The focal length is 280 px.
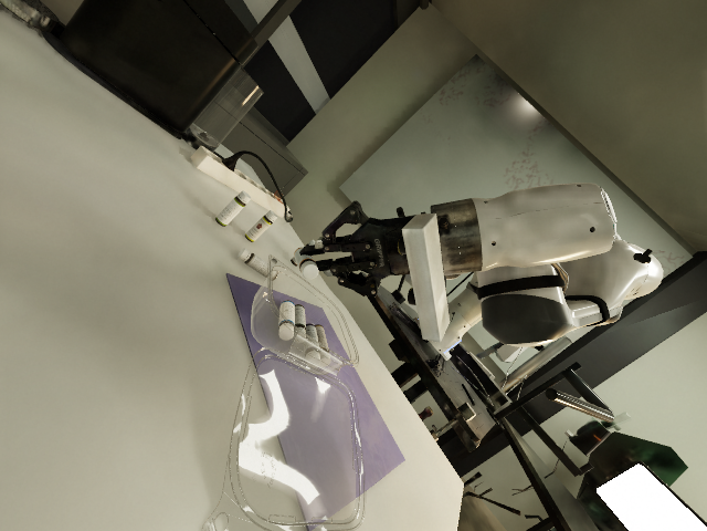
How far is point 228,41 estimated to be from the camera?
24.04 inches

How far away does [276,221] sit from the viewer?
0.852 meters

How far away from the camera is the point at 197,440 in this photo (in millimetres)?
224

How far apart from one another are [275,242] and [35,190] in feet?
1.485

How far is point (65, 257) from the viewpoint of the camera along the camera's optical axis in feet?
0.807

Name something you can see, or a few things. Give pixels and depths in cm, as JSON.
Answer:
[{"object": "black coffee machine", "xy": [186, 69], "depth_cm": 60.8}, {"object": "white power strip", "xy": [225, 175], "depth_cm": 69.3}, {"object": "white bottle", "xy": [232, 209], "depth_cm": 52.0}, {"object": "clear container", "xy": [288, 419], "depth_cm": 28.5}]

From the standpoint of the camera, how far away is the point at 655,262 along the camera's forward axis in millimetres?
472

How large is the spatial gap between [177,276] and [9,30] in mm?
507

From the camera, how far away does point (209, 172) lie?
0.662m

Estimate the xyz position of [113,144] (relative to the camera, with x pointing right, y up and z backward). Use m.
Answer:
(-0.380, 0.191, -0.436)

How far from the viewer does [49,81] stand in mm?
419

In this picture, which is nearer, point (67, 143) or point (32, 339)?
point (32, 339)

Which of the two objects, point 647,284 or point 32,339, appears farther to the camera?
point 647,284

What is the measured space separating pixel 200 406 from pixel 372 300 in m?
0.803

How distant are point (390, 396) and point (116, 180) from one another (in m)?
0.606

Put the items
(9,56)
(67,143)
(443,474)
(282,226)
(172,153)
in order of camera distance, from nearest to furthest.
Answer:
(67,143), (9,56), (443,474), (172,153), (282,226)

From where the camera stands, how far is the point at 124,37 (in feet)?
1.750

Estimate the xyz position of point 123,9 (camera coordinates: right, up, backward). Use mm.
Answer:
(-426, 474, -511)
